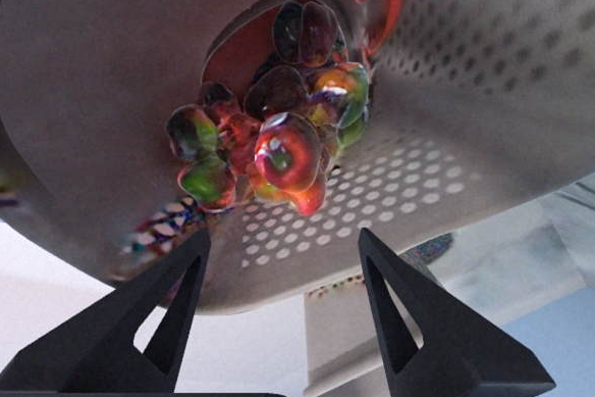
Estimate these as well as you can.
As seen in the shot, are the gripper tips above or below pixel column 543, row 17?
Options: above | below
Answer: below
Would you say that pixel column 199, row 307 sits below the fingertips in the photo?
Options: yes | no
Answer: yes
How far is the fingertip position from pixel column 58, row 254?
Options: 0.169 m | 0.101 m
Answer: 0.169 m
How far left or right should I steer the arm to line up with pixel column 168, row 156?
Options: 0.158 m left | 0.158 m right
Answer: 0.158 m left
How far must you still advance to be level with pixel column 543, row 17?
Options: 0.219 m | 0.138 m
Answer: 0.138 m
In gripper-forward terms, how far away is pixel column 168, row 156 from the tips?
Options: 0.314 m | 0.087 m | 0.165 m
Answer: 0.165 m
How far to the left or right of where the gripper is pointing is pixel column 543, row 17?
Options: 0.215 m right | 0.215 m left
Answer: 0.215 m right
